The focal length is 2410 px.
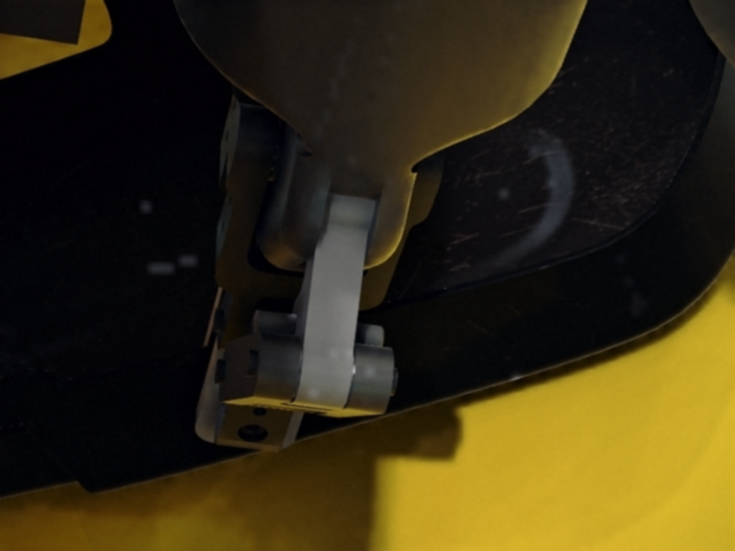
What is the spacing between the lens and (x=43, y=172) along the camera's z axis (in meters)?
0.653

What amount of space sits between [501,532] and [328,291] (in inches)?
4.36

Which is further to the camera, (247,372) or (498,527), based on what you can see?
(498,527)

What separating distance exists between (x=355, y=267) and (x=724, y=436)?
0.381 ft

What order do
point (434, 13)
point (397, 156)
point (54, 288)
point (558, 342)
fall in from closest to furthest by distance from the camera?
1. point (434, 13)
2. point (397, 156)
3. point (558, 342)
4. point (54, 288)

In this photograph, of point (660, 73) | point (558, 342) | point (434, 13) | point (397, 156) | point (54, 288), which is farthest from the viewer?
point (54, 288)

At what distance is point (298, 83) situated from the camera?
0.407 m

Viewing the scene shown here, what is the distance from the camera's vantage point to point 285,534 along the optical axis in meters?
0.548

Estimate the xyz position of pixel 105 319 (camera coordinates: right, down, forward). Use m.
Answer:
(-0.067, 0.011, 0.613)

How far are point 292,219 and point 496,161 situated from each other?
165 millimetres

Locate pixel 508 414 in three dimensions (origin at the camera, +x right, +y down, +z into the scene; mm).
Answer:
(32, 31, 540)

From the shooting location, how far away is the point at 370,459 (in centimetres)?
55.1

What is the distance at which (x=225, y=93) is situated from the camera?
0.637 metres

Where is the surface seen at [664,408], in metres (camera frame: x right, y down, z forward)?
(0.064, 0.029, 0.521)

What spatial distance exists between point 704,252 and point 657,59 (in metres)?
0.083

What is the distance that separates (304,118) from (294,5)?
24 mm

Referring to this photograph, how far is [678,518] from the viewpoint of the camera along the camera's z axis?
50.1 centimetres

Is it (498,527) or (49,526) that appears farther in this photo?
(49,526)

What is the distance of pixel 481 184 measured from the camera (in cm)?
58.2

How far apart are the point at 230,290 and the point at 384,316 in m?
0.044

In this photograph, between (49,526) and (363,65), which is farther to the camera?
(49,526)

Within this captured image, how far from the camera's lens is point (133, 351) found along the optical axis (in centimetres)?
59.7

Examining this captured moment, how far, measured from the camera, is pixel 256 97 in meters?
0.415
